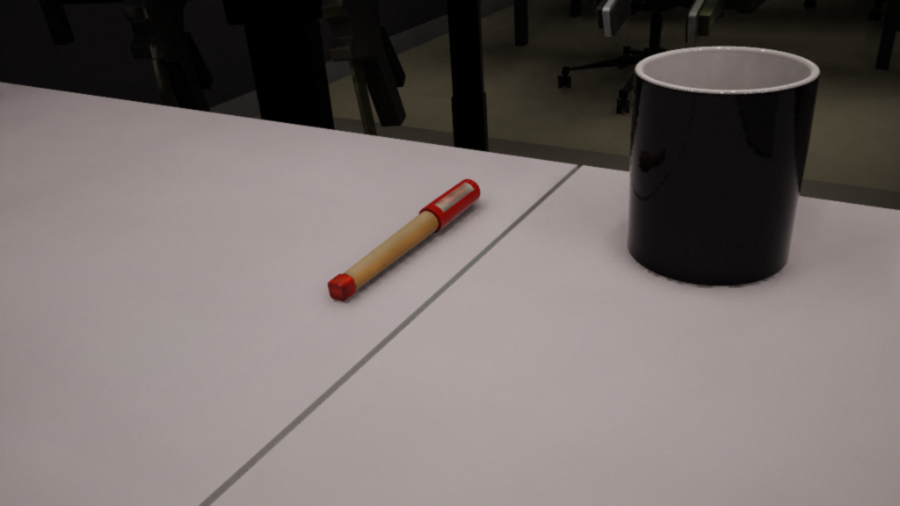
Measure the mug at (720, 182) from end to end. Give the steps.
Real span ≈ 12.6 cm
Edges: (715, 286), (728, 46)
Span in pixels = √((728 − 715)² + (286 − 46)²) = 240 px
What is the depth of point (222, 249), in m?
0.44
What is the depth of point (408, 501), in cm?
26.0
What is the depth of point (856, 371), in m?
0.30
